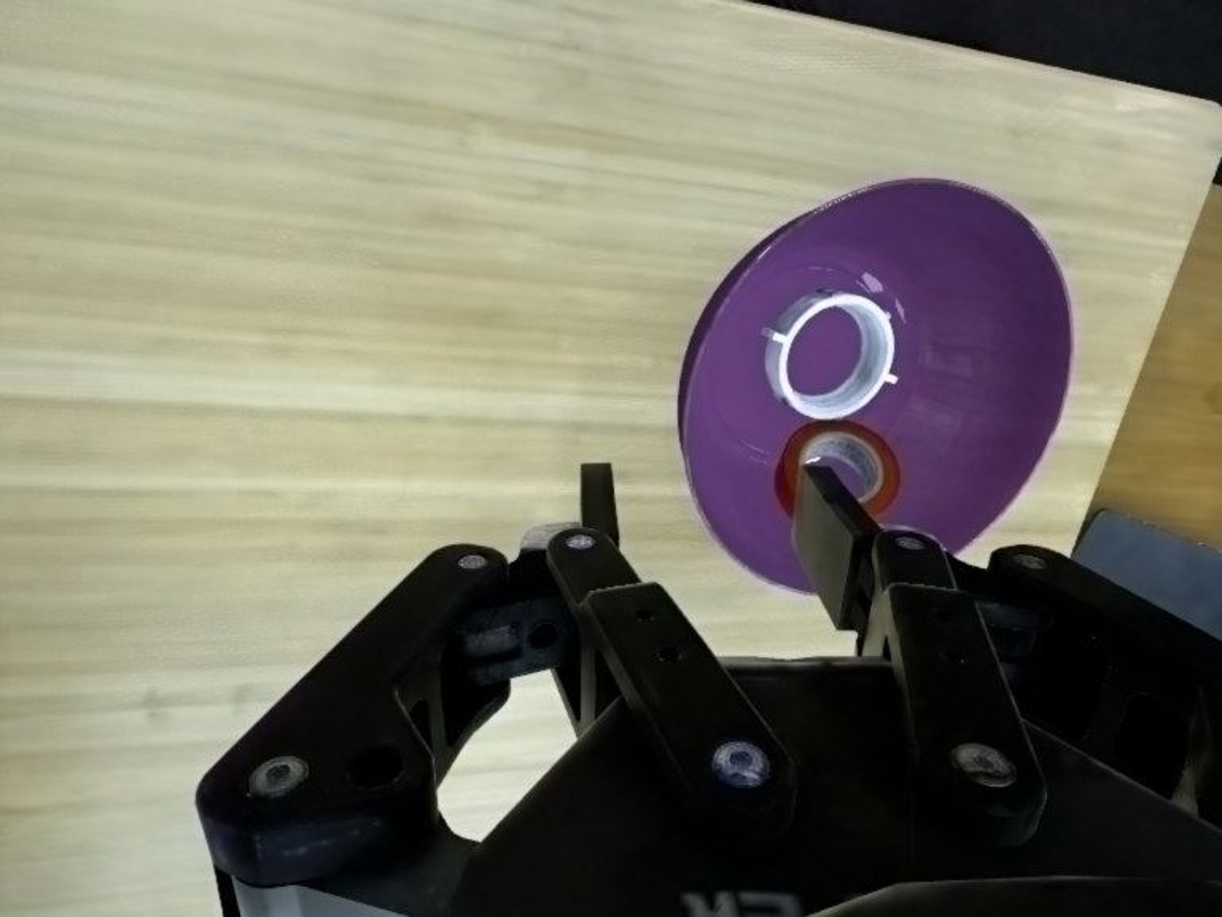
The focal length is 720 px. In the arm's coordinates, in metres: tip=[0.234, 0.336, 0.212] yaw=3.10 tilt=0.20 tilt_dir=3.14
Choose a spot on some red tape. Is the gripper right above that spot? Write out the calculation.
Red tape: pixel (823, 432)
Where the gripper would land: (583, 361)
Gap right in the image ≈ 0.105 m
Gap up in the image ≈ -0.032 m
Image right, in the arm's axes = (cos(yaw), sin(yaw)) = (cos(3.10), sin(3.10)) = (-0.999, 0.042)
Image up, in the arm's axes = (-sin(yaw), cos(yaw)) = (-0.042, -0.999)
Move = gap right × image right + gap up × image up = 0.105 × (-0.999, 0.042) + (-0.032) × (-0.042, -0.999) = (-0.104, 0.036) m
New position = tip + move = (0.234, 0.336) + (-0.104, 0.036) = (0.130, 0.372) m
Length of the move = √((-0.104)² + 0.036²) = 0.110 m
Lined up (within 0.02 m)? 0.110 ≥ 0.02, so no
